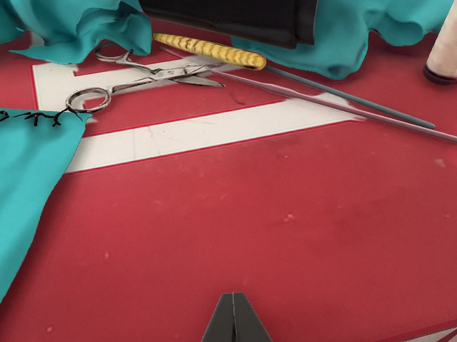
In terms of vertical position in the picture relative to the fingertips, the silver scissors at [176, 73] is further up.
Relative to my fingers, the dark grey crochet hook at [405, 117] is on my right.
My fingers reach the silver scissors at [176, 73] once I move 2.7 cm left, 5.3 cm up and 12.4 cm forward.
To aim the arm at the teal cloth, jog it 5.5 cm left and 7.5 cm up.
